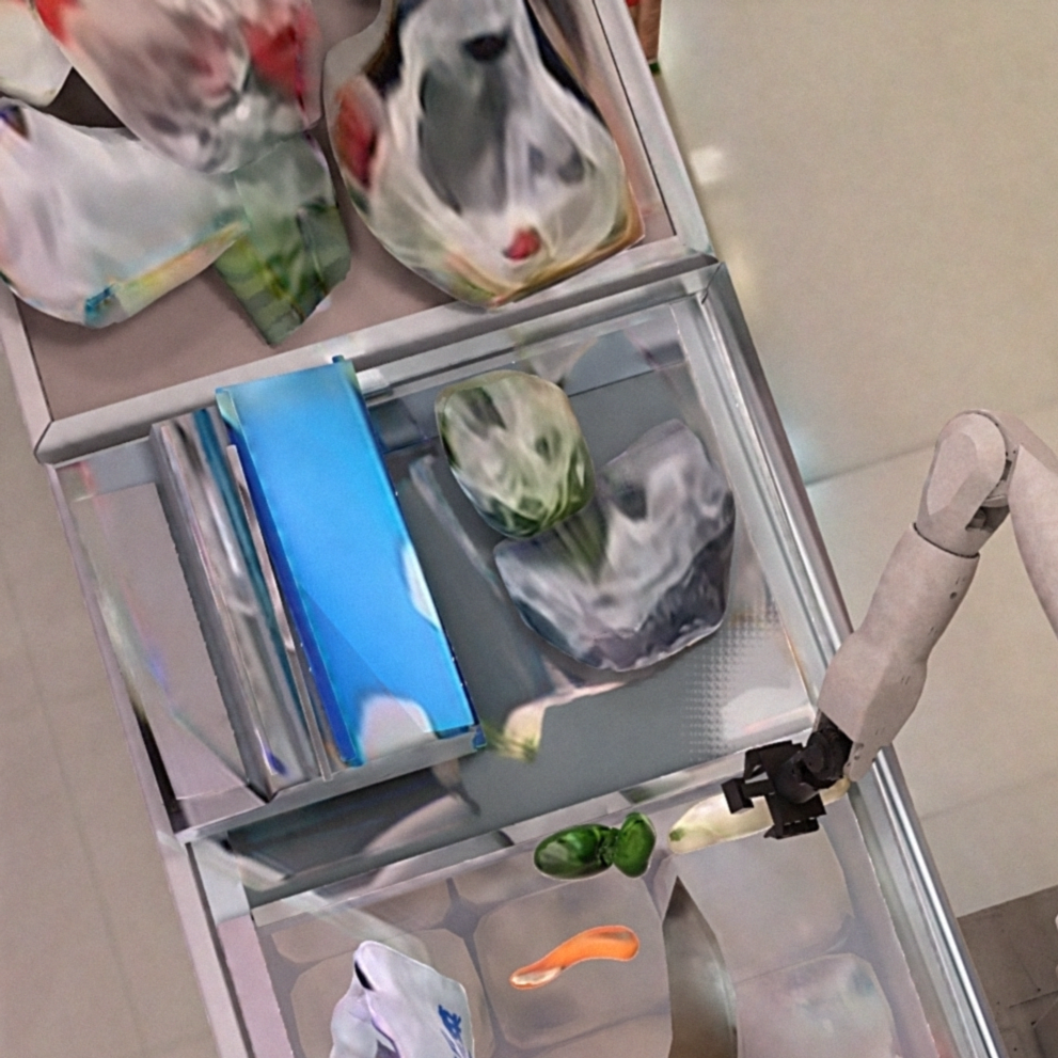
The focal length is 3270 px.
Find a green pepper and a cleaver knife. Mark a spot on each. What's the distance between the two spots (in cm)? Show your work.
Green pepper: at (583, 851), depth ≈ 433.5 cm
Cleaver knife: at (697, 989), depth ≈ 438.3 cm
Offset in the image plane ≈ 24.1 cm
Depth offset = 438.3 - 433.5 = 4.8 cm
Straight-line distance = √(offset in the image plane² + depth offset²) = √(24.1² + 4.8²) = 24.6 cm
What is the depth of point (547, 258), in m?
4.55
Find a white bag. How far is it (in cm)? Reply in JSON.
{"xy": [408, 1007], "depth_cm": 420.9}
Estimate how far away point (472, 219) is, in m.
4.51
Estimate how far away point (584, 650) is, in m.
4.44
